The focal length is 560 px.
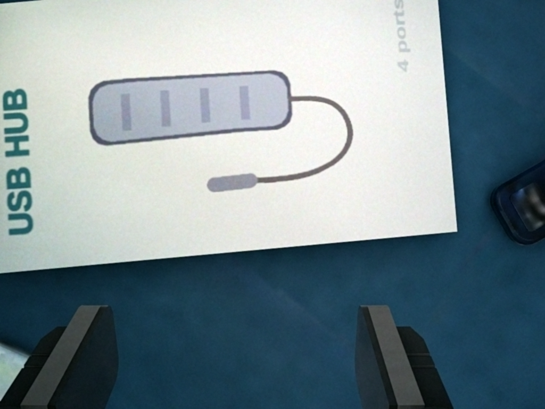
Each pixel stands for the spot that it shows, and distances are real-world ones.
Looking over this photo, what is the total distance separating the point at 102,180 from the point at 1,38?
74 millimetres

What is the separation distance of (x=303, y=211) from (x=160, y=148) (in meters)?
0.064

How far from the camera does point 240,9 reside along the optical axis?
23.7 centimetres

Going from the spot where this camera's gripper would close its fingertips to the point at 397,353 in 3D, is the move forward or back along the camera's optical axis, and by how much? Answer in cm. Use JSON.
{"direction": "back", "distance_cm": 2.3}

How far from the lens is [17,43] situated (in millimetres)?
236

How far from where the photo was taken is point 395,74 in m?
0.235

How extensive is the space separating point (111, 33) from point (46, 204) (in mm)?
76

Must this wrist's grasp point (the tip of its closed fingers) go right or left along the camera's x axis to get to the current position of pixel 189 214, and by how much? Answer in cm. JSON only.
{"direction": "left", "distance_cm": 2.5}

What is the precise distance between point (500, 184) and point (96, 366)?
19.1cm

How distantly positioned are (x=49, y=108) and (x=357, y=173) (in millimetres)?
131

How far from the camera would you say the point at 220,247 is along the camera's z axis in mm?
231

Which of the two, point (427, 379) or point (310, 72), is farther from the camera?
point (310, 72)

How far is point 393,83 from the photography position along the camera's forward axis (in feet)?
0.770

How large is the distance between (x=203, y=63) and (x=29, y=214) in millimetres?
96

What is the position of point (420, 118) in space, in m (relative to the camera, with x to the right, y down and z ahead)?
(0.061, -0.036, 0.234)

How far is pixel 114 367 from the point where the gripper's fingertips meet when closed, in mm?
31

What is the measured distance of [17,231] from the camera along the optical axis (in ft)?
0.760

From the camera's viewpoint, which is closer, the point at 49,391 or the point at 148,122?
the point at 49,391

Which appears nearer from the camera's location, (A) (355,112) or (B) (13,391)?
(B) (13,391)

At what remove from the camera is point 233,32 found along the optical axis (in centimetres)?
23.6

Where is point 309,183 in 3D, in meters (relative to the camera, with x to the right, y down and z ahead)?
(0.015, -0.009, 0.233)

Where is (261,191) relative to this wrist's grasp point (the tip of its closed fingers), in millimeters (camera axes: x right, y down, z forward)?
(5, -39, 91)

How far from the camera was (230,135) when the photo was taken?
0.767 ft

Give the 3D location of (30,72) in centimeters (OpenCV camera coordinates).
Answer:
(-10.1, -5.5, 23.5)

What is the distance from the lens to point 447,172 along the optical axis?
0.233 m
